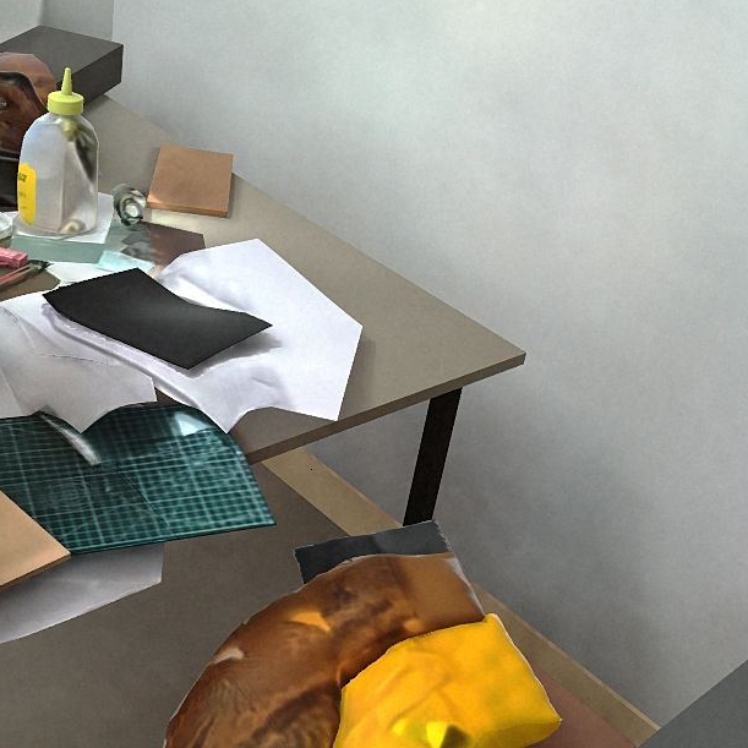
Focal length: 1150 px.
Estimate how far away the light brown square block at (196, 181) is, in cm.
169.6
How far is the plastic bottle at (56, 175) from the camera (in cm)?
151.1
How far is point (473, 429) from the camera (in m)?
1.966
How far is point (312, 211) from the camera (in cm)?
212.4
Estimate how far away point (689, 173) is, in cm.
156.1
